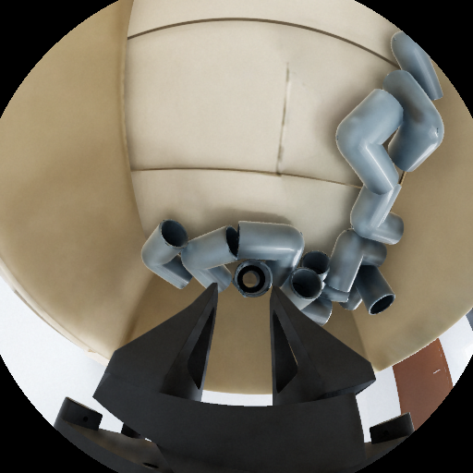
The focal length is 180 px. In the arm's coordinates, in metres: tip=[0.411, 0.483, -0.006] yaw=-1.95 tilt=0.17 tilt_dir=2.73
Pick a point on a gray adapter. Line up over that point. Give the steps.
Gray adapter: pixel (260, 287)
Going straight down, the gripper lands at: (245, 265)
Offset right in the picture ≈ 0.013 m
Offset up in the picture ≈ -0.017 m
Picture right, in the arm's axes = (cos(yaw), sin(yaw)) = (cos(-1.95), sin(-1.95)) = (-0.370, -0.929)
Picture up, in the arm's axes = (-sin(yaw), cos(yaw)) = (0.929, -0.370)
Move = offset right · picture right + offset up · picture up = 0.013 · (-0.370, -0.929) + (-0.017) · (0.929, -0.370) = (-0.021, -0.006) m
New position = tip + move = (0.411, 0.483) + (-0.021, -0.006) = (0.390, 0.477) m
Length of the move = √((-0.021)² + (-0.006)²) = 0.022 m
Lined up before moving (within 0.02 m)? 0.022 ≥ 0.02, so no
